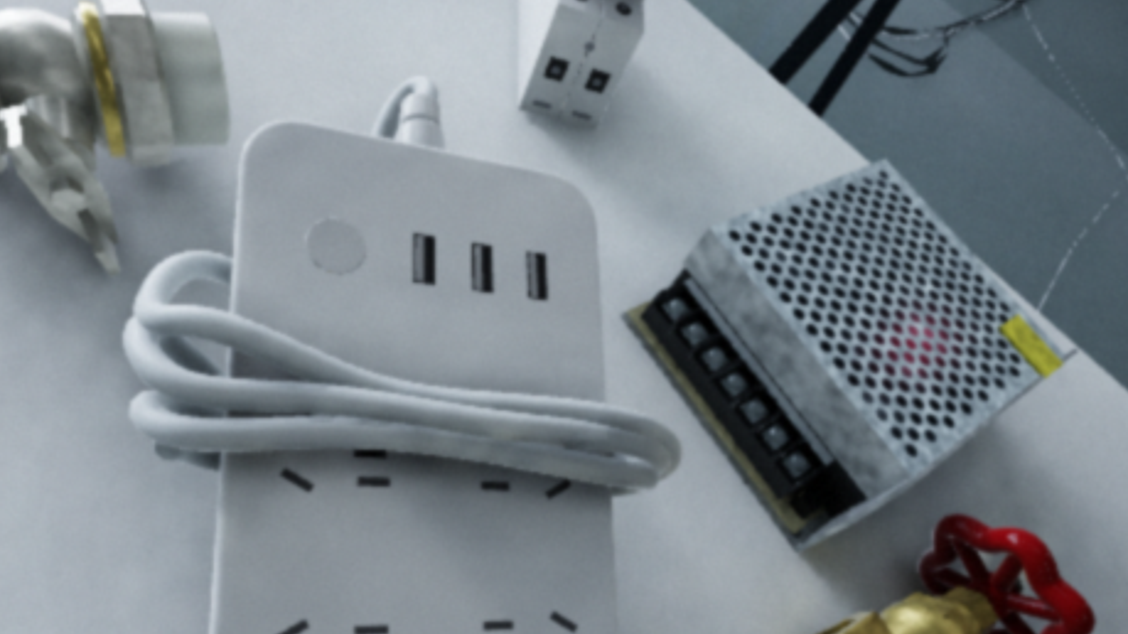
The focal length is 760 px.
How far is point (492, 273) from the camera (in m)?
0.174
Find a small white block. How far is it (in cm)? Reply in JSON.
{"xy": [578, 72], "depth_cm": 29.0}
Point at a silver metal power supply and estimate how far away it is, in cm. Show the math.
Pixel: (807, 296)
Endpoints: (745, 213), (943, 460)
Apparent size = sqrt((943 - 745)**2 + (460 - 213)**2) = 317 px
True size ~ 9.9 cm
Distance = focal length * true size / apparent size = 760 * 9.9 / 317 = 23.7 cm
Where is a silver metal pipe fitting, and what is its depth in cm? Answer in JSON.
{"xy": [168, 74], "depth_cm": 20.7}
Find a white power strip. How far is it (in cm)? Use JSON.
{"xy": [455, 632], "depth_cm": 15.3}
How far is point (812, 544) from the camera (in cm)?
23.7
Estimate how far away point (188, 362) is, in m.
0.165
